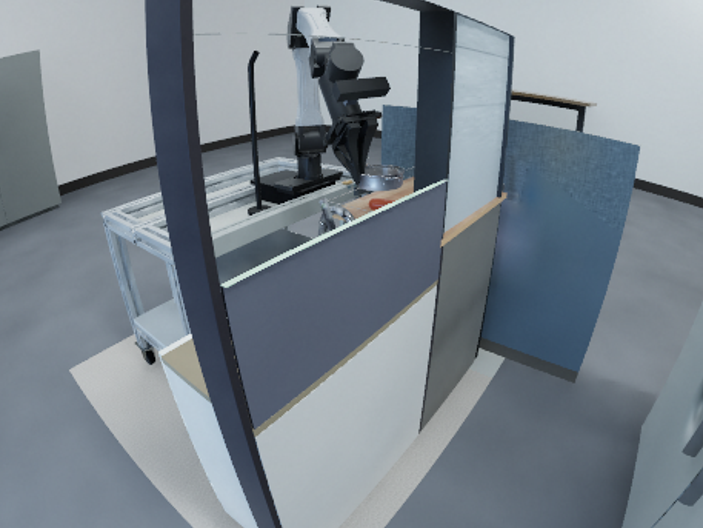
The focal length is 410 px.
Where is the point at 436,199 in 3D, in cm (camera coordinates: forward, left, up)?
(65.1, -13.6, 10.4)

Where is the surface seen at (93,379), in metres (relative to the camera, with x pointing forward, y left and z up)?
(1.087, 0.813, -0.356)

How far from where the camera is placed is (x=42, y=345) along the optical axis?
47.87 inches

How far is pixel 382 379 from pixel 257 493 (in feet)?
0.92

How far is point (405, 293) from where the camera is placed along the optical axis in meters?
0.65

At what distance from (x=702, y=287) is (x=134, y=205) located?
239.7 centimetres

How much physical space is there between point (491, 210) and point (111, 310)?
1.41m

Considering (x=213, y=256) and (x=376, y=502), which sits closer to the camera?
(x=213, y=256)

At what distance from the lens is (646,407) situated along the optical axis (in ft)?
3.08

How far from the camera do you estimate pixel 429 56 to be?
0.59m

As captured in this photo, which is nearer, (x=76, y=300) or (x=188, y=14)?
(x=188, y=14)

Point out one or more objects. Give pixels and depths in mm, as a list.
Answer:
- silver metal pan (377, 180): 719 mm

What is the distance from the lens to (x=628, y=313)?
137.7 centimetres

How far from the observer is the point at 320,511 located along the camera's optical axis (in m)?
0.63

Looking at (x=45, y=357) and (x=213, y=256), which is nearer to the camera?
(x=213, y=256)

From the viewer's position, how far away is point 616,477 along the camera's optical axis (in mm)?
752

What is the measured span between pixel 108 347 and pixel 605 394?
5.249ft

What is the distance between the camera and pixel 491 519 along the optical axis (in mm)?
714
